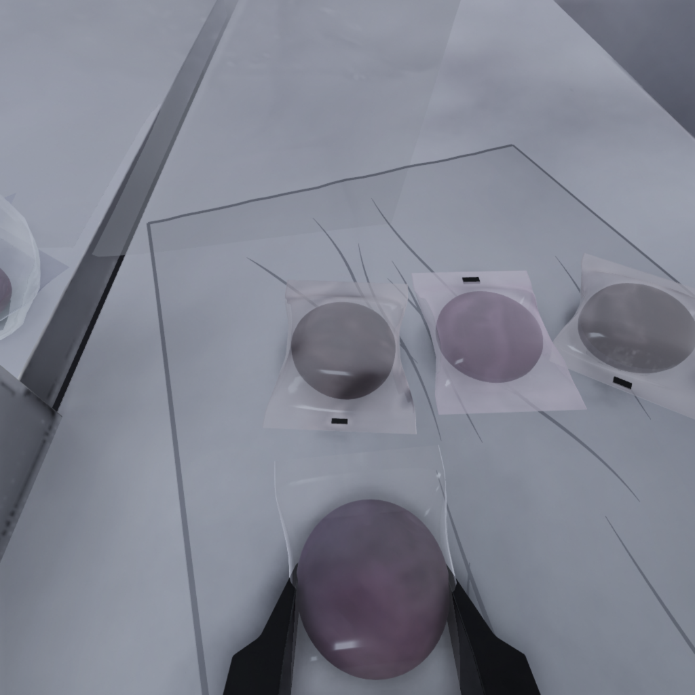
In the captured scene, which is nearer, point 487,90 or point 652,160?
point 652,160

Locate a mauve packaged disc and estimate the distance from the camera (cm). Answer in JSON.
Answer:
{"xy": [499, 309], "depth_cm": 18.2}

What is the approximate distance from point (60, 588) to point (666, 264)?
320mm

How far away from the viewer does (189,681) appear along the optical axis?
124 millimetres

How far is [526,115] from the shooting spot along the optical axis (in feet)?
1.126

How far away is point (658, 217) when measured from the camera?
0.262m

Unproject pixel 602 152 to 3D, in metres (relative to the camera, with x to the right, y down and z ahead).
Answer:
(0.189, -0.145, 0.309)

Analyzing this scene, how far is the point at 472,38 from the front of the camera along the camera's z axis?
1.467 ft

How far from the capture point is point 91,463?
164 mm

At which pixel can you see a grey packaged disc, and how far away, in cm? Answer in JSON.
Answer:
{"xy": [349, 336], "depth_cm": 17.2}

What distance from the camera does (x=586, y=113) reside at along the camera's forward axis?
34.6 centimetres

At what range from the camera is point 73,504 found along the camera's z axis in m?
0.155

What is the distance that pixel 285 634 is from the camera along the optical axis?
0.102m

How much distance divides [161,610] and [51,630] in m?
0.034

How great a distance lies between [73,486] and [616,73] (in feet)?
1.748

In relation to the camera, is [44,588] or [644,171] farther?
[644,171]

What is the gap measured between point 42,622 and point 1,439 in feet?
0.201

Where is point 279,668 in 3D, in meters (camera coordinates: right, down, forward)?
(-0.015, 0.072, 0.093)

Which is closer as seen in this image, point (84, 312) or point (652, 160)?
point (84, 312)
